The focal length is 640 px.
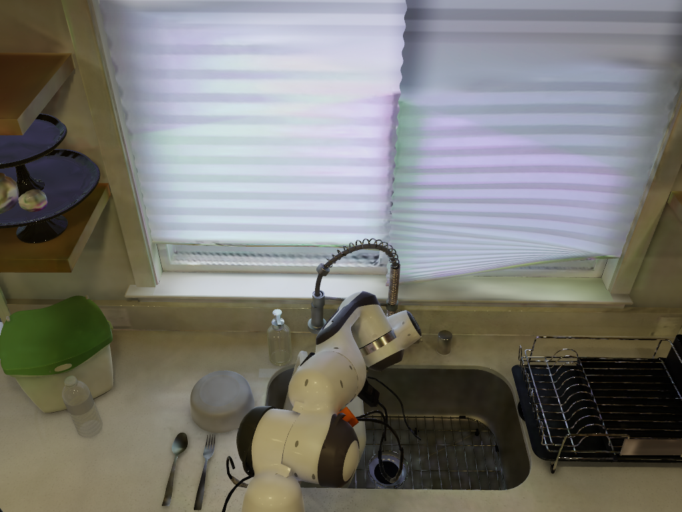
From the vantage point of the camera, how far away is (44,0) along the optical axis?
1.374m

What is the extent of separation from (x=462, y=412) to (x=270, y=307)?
2.268 feet

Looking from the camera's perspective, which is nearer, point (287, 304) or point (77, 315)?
point (77, 315)

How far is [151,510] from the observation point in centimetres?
152.3

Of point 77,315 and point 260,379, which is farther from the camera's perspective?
point 260,379

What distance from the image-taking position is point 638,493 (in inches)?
61.75

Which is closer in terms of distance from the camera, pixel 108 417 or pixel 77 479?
pixel 77 479

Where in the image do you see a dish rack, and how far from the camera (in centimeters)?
(598,391), 172.0 centimeters

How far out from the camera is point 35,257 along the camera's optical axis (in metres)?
1.424

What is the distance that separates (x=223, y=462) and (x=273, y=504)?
658mm

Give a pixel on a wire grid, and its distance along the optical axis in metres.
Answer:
[415, 431], 1.957 metres

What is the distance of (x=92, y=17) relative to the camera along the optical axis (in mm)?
1388

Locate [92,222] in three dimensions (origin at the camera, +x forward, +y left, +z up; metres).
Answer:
(1.556, 0.607, 0.082)

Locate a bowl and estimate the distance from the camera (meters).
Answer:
(232, 397), 1.697 meters

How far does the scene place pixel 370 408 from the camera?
2009 mm

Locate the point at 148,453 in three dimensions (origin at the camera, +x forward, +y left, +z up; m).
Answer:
(1.643, 0.497, -0.509)

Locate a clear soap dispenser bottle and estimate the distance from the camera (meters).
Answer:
[284, 355], 1.844 meters

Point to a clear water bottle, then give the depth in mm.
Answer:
[84, 422], 1635 mm

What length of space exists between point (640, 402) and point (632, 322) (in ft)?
1.059

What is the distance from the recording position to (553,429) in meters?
1.644

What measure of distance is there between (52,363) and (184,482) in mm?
441

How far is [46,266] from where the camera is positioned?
1.430 metres
